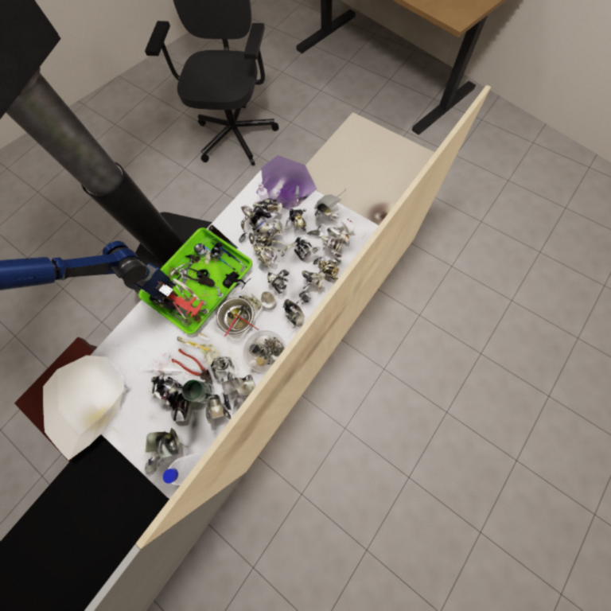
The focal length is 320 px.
Distance of the cream-white faceted shell seen at (71, 426) from the lens, in meters? Answer in JSON.
Answer: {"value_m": 1.06}
In three-dimensional space, how far apart are the metal bowl seen at (221, 315) and the cream-white faceted shell seen at (71, 426), in meters? Answer in JSON.
Answer: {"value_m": 0.61}
From the camera's viewpoint, is pixel (394, 274) closer in than the metal bowl seen at (221, 315)? Answer in JSON.
Answer: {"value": false}
